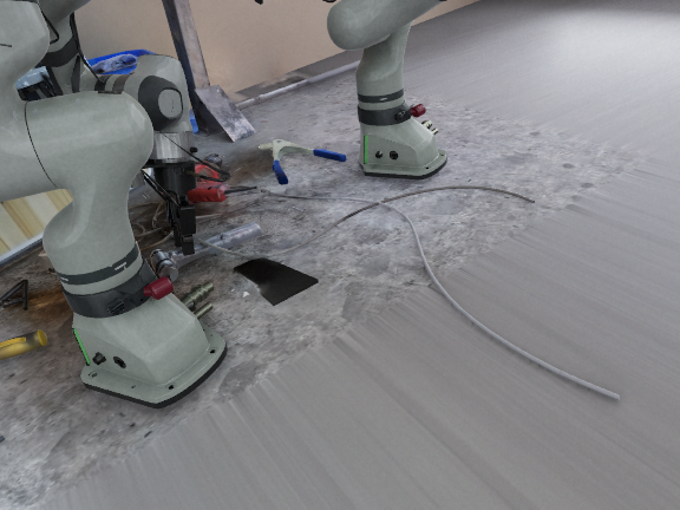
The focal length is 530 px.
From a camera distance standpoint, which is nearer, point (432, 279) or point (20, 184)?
point (20, 184)

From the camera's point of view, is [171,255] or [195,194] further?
[195,194]

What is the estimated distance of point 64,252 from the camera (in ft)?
2.301

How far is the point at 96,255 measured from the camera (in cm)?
71.3

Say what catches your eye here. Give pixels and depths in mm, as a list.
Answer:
- light grey pipe (307,82): 2060 mm
- flat black plate (262,280): 988 mm

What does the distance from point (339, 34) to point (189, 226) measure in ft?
1.635

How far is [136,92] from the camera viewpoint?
33.44 inches

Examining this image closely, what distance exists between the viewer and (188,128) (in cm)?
98.3

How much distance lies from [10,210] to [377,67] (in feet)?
2.874

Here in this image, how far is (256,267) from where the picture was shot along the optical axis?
1028 millimetres

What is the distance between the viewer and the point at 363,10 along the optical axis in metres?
1.072

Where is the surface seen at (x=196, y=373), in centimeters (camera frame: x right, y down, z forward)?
(-20.5, 17.0, 77.0)

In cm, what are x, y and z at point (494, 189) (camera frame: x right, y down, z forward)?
(34.3, -14.6, 117.3)

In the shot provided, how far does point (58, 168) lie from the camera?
0.646 metres

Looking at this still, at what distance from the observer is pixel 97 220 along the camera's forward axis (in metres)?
0.693

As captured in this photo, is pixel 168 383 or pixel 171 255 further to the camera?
pixel 171 255

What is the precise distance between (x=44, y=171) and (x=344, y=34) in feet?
2.217

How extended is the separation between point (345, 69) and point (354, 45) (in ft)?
3.625
